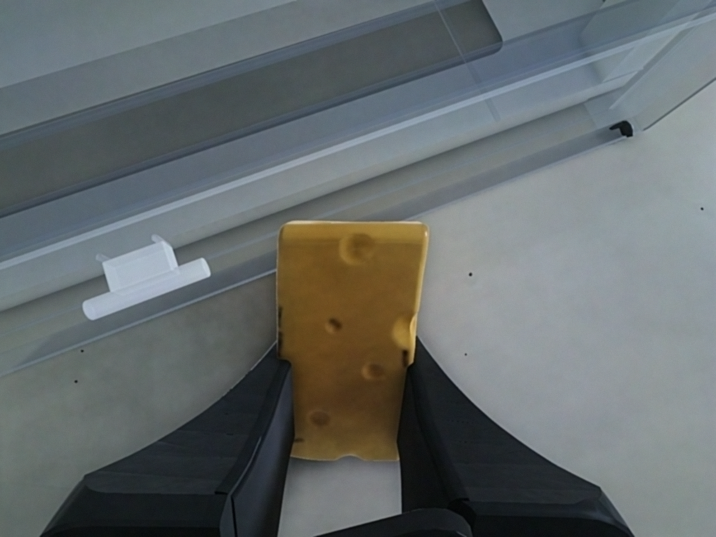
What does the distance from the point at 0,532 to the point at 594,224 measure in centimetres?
20.7

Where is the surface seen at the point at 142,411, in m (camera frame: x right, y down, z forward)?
(-0.065, 0.044, 0.131)

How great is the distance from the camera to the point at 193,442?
70 millimetres

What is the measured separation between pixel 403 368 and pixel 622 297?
0.091m

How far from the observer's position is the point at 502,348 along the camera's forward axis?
0.141 meters

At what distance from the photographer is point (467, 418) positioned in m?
0.082

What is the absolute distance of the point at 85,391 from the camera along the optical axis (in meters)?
0.131

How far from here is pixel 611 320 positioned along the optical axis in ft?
0.474

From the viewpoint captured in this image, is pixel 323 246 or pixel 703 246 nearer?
pixel 323 246

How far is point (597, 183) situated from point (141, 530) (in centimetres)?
16.5

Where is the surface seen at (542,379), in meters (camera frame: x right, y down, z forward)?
(0.060, 0.036, 0.139)

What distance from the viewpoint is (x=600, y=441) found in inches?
5.35

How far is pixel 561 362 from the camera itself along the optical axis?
14.1cm

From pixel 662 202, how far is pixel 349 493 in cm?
14.6

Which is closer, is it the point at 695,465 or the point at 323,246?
the point at 323,246

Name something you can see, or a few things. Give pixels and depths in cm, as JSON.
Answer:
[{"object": "yellow block", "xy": [333, 323], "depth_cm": 9.9}]

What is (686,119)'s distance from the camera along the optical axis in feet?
0.534
